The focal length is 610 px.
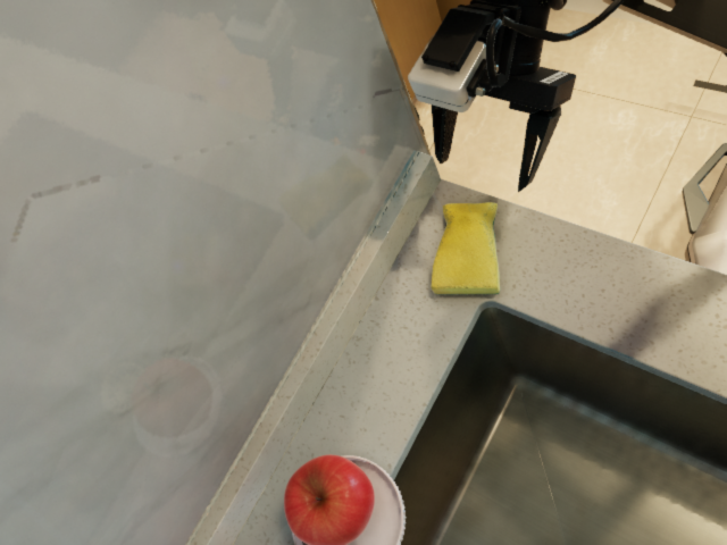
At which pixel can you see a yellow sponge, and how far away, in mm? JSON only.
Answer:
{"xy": [461, 258], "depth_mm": 571}

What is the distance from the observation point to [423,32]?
5.443ft

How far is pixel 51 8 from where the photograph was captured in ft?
0.883

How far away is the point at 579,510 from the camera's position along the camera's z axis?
0.673 meters

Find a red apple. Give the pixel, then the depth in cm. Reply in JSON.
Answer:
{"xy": [312, 491], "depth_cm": 48.6}

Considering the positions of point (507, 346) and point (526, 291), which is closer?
point (526, 291)

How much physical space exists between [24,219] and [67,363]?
3.69 inches

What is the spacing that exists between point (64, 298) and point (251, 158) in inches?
5.92

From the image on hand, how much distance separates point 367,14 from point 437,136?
0.123m

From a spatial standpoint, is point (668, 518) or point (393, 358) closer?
point (393, 358)

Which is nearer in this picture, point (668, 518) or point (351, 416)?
point (351, 416)

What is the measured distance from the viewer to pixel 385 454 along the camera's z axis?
54.5cm

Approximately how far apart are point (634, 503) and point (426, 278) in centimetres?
33.8

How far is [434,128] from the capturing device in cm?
53.1

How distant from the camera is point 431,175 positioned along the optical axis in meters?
0.615

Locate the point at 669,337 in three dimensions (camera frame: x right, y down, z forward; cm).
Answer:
(25.5, 5.4, 51.1)

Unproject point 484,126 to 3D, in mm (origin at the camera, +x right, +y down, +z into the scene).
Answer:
(324, -391, 1647)

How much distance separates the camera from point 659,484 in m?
0.658

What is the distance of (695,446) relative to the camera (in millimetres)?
624
